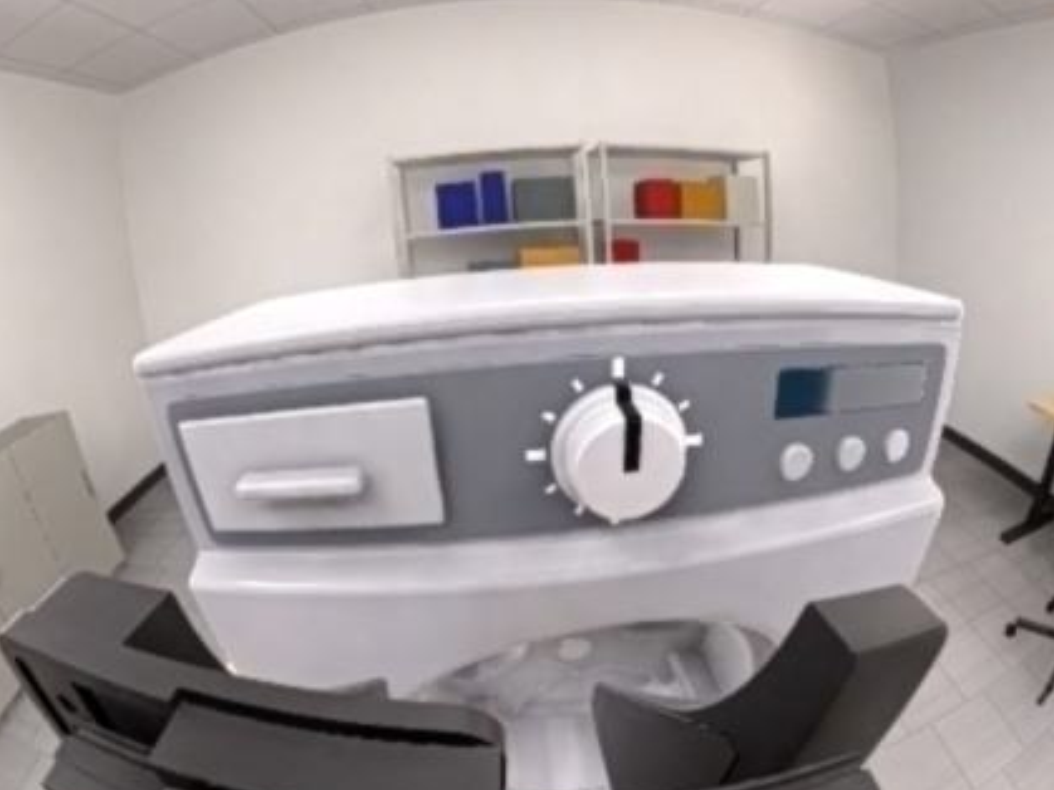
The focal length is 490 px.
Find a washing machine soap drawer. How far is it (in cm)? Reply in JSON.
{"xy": [363, 479], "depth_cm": 16.1}
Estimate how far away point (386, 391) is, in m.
0.16
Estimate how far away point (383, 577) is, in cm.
17.6
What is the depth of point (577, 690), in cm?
37.0
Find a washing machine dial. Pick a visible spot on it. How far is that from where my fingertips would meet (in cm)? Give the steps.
Where the fingertips would meet: pixel (490, 694), depth ≈ 14.1 cm
Washing machine dial: pixel (599, 456), depth ≈ 14.8 cm
Forward = object depth - fingertip depth = 14.8 - 14.1 = 0.7 cm
Right of the fingertips ≈ 3.4 cm
Down from the fingertips ≈ -7.7 cm
Total distance = sqrt(forward^2 + right^2 + down^2) = sqrt(0.7^2 + 3.4^2 + (-7.7)^2) = 8.4 cm
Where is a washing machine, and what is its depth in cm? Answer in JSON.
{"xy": [843, 461], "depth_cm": 16.9}
